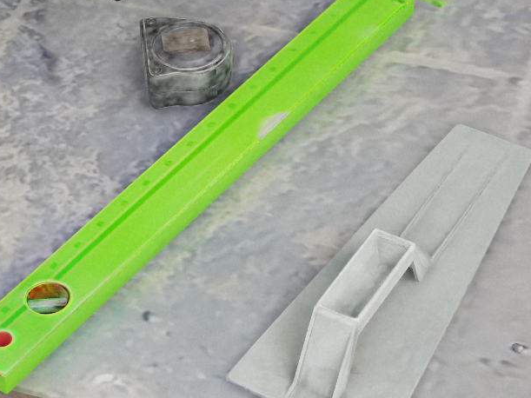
> Which object has the greater depth, the tape measure or the grey float?
The tape measure
> I need the width of the tape measure.
~0.07 m
> distance from camera to the green spirit level?
~1.40 m
